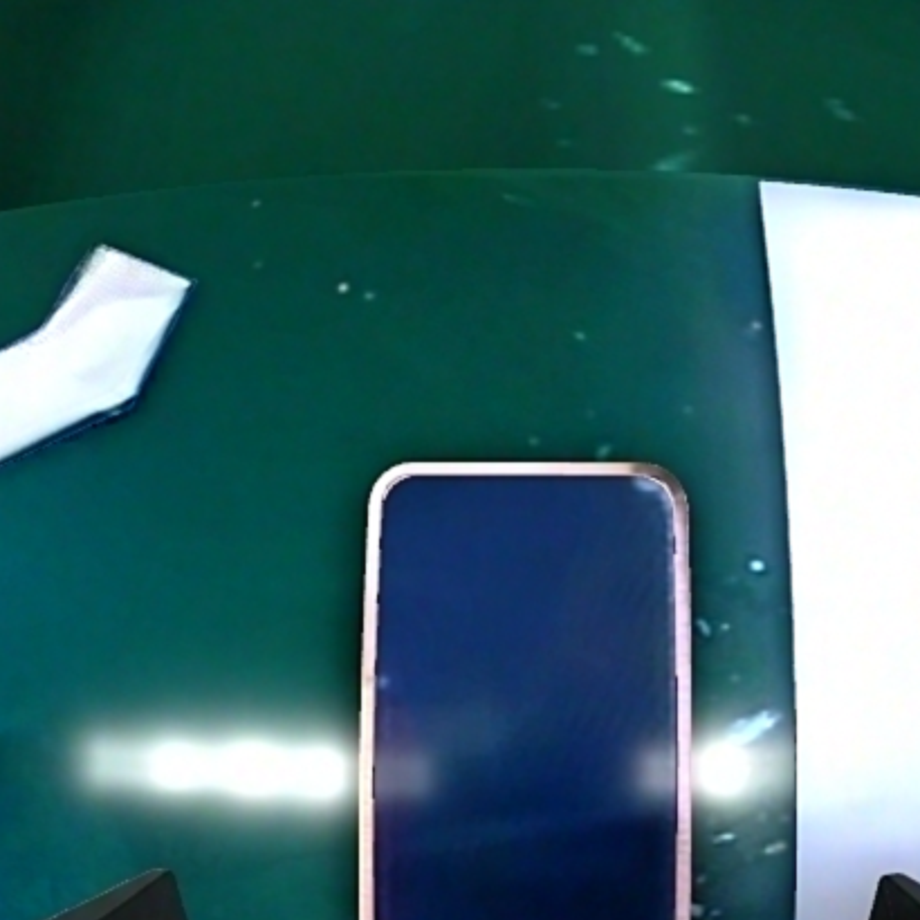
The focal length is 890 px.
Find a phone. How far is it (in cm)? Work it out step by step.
Position in the image: (510, 741)
Endpoints: (359, 783), (690, 783)
Size in the image = 690 − 359 = 331 px
Real size ≈ 7.8 cm
Depth = focal length × real size / size in the image = 890 × 7.8 / 331 = 21.0 cm
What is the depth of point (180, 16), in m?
0.270
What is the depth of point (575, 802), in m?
0.200
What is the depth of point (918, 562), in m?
0.220
